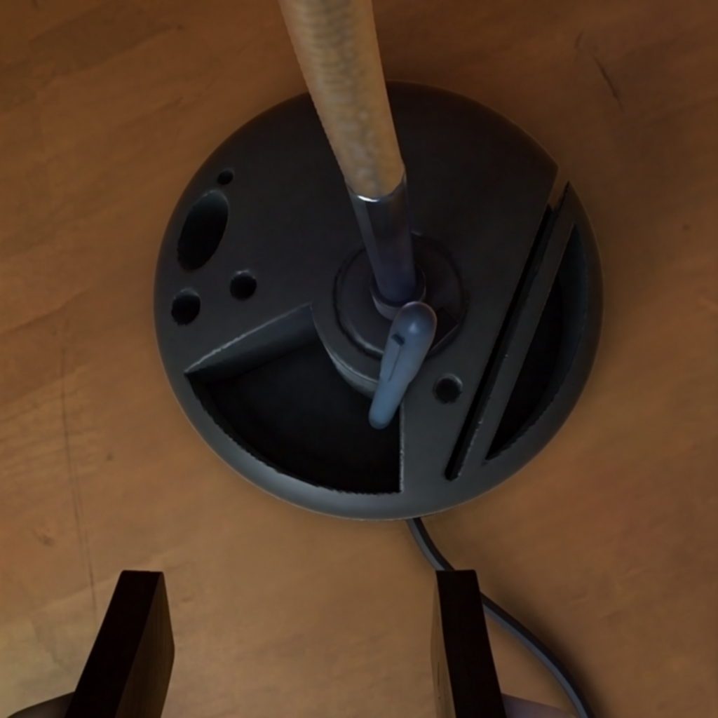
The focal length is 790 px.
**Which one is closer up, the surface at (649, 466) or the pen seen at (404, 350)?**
the pen seen at (404, 350)

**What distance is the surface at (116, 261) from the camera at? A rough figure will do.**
about 35 cm

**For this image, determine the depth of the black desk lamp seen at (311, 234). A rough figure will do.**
about 27 cm

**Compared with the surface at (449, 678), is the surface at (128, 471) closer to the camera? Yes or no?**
no

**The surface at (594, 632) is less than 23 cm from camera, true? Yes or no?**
no

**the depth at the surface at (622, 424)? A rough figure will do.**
about 32 cm

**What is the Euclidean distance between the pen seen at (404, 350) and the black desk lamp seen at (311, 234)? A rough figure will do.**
about 10 cm

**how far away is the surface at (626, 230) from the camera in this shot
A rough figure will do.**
about 34 cm

